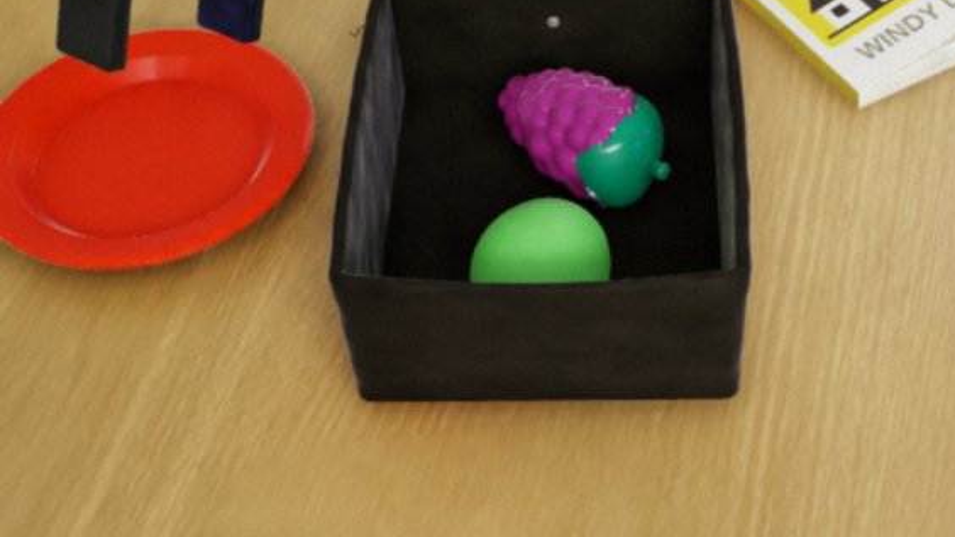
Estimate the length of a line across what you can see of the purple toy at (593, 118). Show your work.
Actual size: about 4.1 cm
Opposite edges: (555, 179), (614, 86)
Apparent size = sqrt((614 - 555)^2 + (179 - 86)^2) = 110 px
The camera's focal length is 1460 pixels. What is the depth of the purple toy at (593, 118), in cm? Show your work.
Depth = focal length * actual size / apparent size = 1460 * 4.1 / 110 = 54.4 cm
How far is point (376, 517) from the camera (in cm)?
48.6
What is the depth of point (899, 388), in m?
0.508
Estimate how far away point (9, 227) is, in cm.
55.9
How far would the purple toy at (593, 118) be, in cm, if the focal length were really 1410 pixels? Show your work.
Depth = focal length * actual size / apparent size = 1410 * 4.1 / 110 = 52.6 cm
